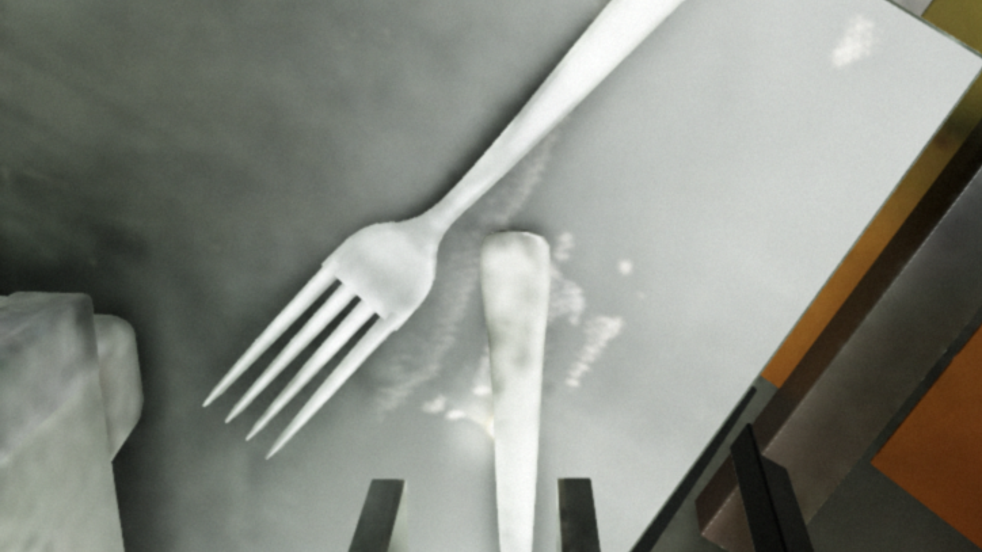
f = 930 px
The horizontal and vertical correction to target pixel x=573, y=11 is 0.020 m to the right and 0.099 m up.
The horizontal and vertical correction to target pixel x=305, y=114 is 0.044 m to the left and 0.075 m up.
Measured at the fingertips, my distance to the utensil at x=514, y=421 is 0.051 m.
The gap from the gripper tips to pixel x=596, y=444 is around 0.062 m.
